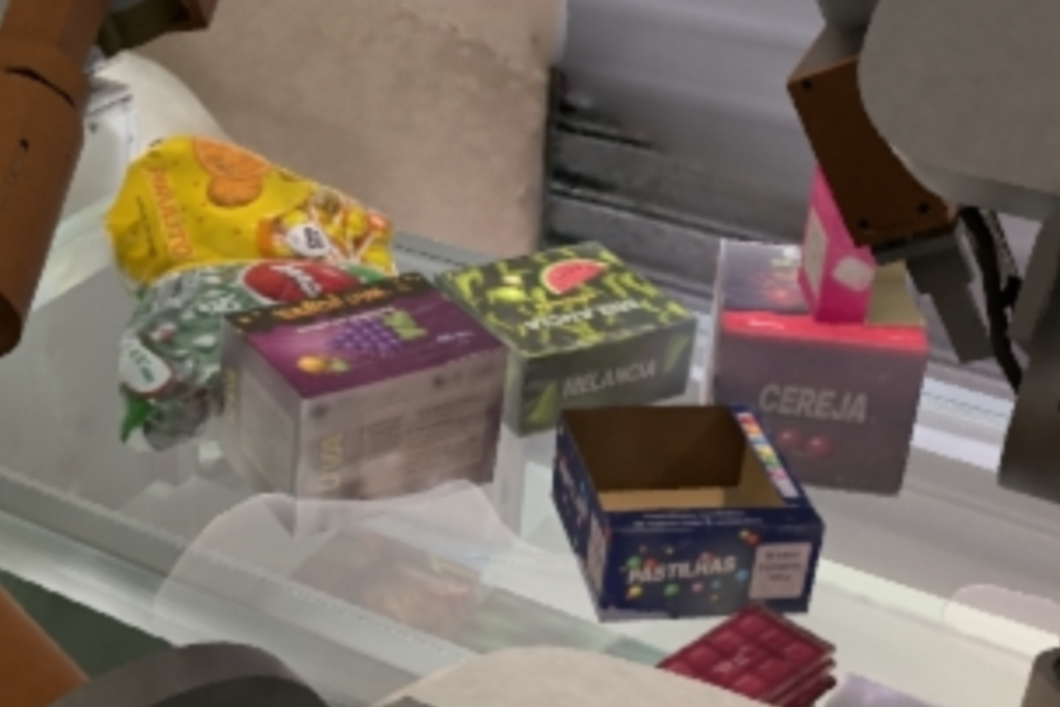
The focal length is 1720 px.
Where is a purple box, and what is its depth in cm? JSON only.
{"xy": [383, 421], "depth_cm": 97.8}
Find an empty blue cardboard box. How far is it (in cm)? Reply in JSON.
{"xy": [680, 526], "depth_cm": 90.4}
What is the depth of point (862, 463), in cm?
103.1
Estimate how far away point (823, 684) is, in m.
0.874
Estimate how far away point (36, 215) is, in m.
0.735
